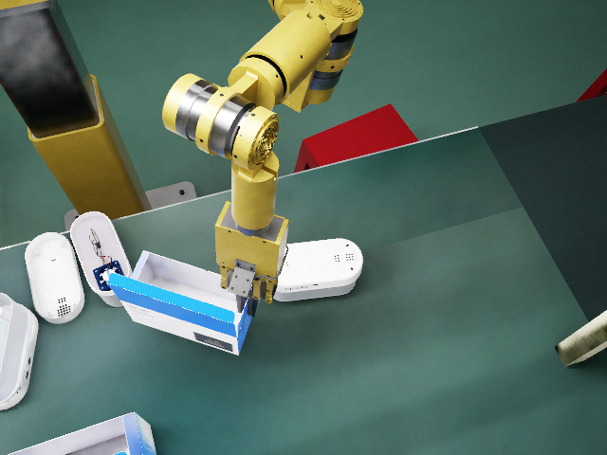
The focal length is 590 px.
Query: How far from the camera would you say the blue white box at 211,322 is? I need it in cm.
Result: 83.6
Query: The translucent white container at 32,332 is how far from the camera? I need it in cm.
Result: 103.2
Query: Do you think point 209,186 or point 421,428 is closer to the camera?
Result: point 421,428
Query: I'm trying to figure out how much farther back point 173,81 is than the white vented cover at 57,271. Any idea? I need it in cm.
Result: 121.6
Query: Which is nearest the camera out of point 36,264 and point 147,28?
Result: point 36,264
